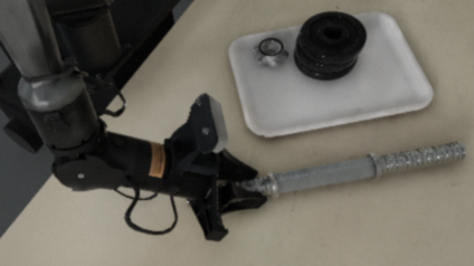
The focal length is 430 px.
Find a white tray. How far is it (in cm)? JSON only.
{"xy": [305, 100], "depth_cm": 62.5}
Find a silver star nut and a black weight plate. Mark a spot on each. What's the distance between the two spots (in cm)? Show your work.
Silver star nut: pixel (280, 50), depth ~ 65.2 cm
Black weight plate: pixel (353, 43), depth ~ 61.1 cm
Offset across the image ~ 9.7 cm
Depth offset = 65.2 - 61.1 = 4.1 cm
Distance = sqrt(offset across the image**2 + depth offset**2) = sqrt(9.7**2 + 4.1**2) = 10.5 cm
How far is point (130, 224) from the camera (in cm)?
46.2
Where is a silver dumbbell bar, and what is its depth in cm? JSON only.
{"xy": [380, 164], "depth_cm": 53.2}
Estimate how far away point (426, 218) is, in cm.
52.6
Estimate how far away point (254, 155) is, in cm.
59.6
